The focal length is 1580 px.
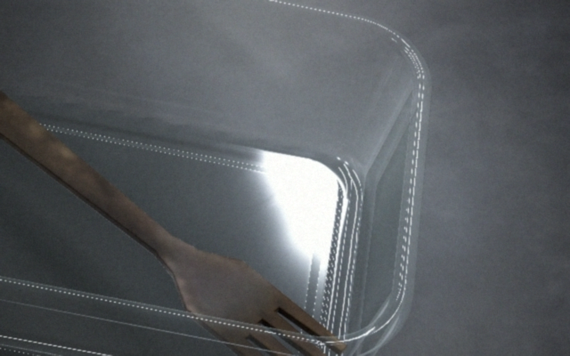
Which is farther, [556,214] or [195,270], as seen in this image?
[556,214]

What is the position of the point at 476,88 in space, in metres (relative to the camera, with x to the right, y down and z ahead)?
(0.069, -0.032, 0.570)

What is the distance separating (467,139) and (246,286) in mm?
120

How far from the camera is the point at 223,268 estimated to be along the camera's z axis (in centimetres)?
47.6

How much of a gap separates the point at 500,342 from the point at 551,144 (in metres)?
0.09

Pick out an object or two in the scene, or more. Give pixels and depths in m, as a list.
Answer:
- utensil (256, 303): 0.469 m

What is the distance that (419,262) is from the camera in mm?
517

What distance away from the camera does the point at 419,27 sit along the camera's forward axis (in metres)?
0.58

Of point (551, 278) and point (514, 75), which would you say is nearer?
point (551, 278)

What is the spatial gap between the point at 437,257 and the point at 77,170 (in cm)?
12.2

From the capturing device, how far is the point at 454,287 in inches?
20.21

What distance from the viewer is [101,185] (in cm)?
48.9

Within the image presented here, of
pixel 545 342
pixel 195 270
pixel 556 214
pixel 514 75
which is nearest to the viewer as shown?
pixel 195 270

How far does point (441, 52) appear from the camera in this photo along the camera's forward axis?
57.9cm

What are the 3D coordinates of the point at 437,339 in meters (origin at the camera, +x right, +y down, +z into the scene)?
(0.048, 0.051, 0.500)

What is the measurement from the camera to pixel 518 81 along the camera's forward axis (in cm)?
57.6

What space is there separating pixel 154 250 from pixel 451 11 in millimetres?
177

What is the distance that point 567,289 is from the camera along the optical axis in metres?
0.52
